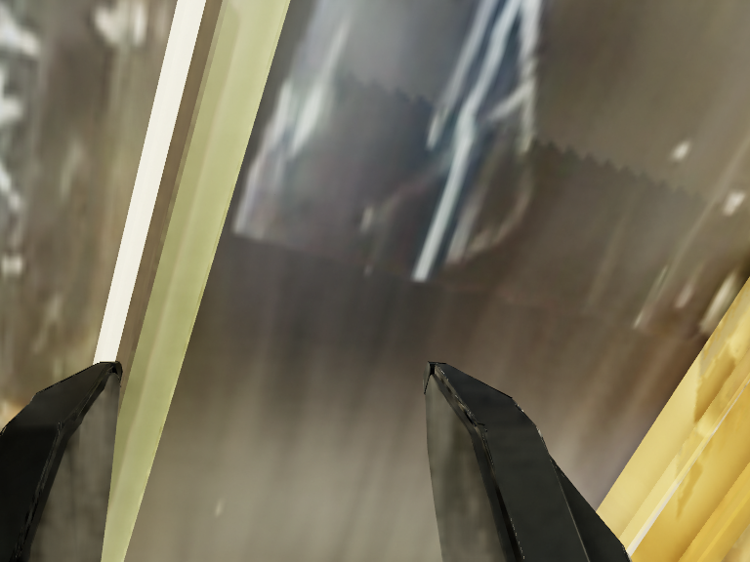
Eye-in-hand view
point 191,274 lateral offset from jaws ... left: 1.6 cm
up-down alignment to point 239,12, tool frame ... up: 5.1 cm
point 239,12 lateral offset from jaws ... left: 0.6 cm
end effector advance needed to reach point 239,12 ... 2.8 cm
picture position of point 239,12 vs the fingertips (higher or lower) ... higher
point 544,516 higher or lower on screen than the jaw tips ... lower
